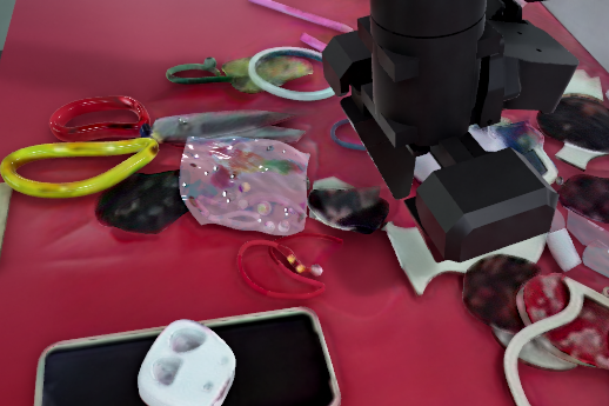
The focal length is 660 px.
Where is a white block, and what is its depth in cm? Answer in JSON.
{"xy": [168, 372], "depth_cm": 36.4}
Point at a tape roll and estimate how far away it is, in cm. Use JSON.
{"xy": [253, 62], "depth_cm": 63.4}
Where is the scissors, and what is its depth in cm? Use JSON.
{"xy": [222, 128], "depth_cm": 55.4}
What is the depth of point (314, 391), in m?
0.38
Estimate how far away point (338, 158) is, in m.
0.55
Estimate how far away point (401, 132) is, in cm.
34.7
